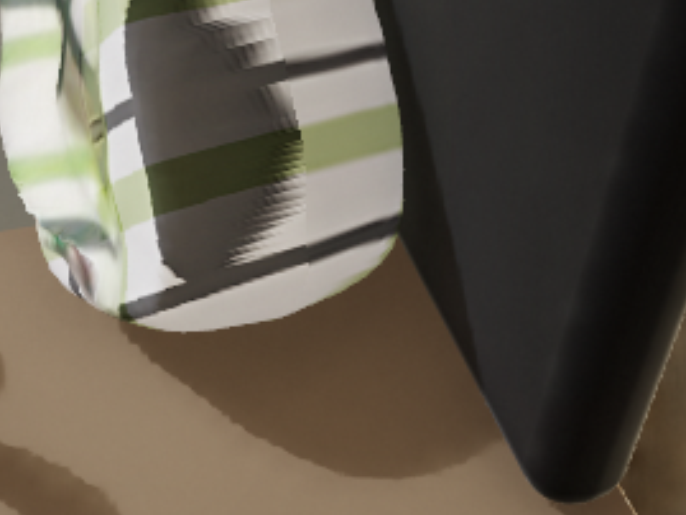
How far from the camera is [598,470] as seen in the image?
347 mm

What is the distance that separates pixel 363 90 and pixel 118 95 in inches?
2.58

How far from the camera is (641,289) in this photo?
0.305 metres

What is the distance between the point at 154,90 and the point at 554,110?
87mm

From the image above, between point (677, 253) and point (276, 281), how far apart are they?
0.319 ft

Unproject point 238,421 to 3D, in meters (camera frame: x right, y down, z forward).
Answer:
(-0.025, 0.040, 0.371)

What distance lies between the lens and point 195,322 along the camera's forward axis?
13.58 inches

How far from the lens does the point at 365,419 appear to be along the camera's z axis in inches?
14.79

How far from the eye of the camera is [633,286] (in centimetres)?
30.5

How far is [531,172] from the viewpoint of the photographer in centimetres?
32.6

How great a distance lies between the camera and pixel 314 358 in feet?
1.274

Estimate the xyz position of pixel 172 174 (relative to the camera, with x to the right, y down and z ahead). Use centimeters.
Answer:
(-3.7, -1.8, 33.4)

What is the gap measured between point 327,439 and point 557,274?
0.079 m

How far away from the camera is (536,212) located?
12.89 inches

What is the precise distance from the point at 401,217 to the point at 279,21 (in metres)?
0.063

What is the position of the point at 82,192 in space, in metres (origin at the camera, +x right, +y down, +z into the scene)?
(-0.061, -0.015, 0.359)

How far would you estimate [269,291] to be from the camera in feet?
1.162
